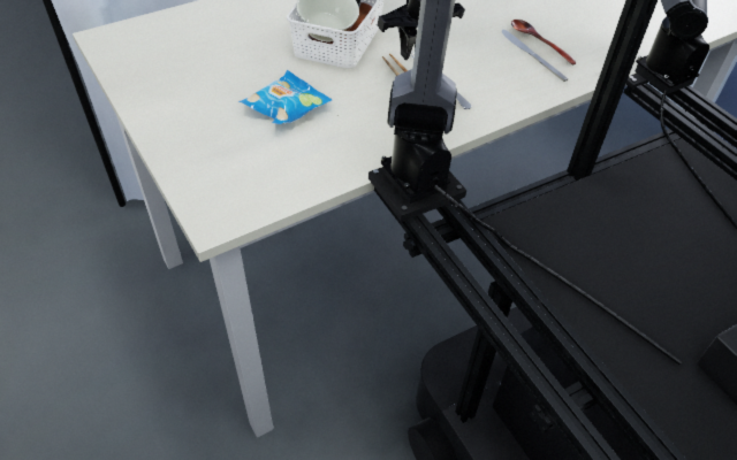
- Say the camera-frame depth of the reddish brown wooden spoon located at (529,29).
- Its depth is about 1413 mm.
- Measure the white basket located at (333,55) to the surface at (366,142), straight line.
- About 239 mm, straight-line.
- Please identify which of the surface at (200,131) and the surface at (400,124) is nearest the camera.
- The surface at (400,124) is nearer the lens.
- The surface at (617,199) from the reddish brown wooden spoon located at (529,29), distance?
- Estimated: 489 mm.
